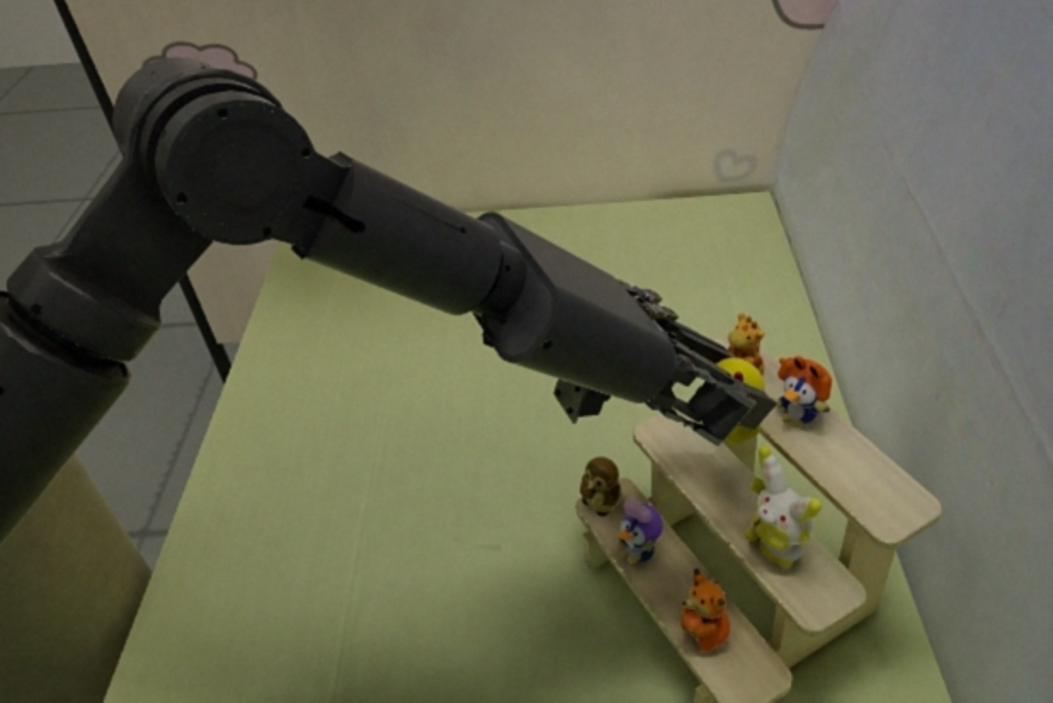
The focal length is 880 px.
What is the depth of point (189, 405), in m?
1.90
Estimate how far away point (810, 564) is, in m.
0.57
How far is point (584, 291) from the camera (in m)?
0.43
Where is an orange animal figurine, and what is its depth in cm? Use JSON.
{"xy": [710, 620], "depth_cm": 57.7}
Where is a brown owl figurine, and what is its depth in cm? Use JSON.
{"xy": [606, 482], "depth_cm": 65.5}
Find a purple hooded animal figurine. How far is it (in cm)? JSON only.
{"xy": [642, 540], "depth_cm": 61.7}
